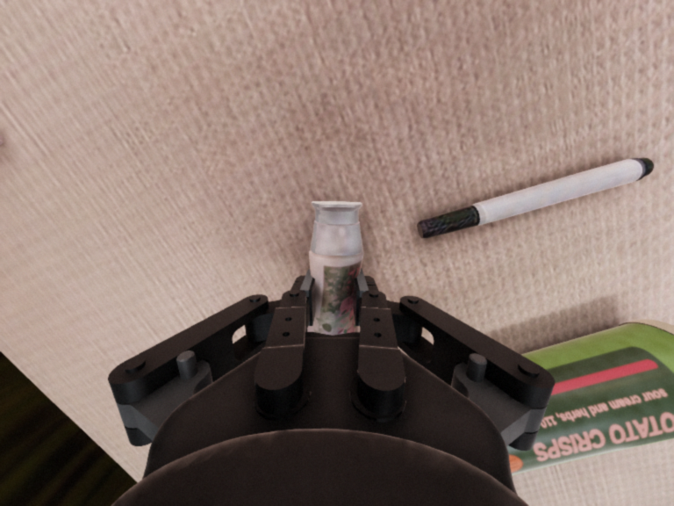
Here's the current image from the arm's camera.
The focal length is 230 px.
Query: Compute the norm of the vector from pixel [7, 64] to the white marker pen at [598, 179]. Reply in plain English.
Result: The distance is about 15.0 inches.
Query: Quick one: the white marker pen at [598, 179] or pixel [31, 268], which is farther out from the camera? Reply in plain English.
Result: Pixel [31, 268] is further away.
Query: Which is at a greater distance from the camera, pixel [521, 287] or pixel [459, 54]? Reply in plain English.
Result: Pixel [521, 287] sits farther back.
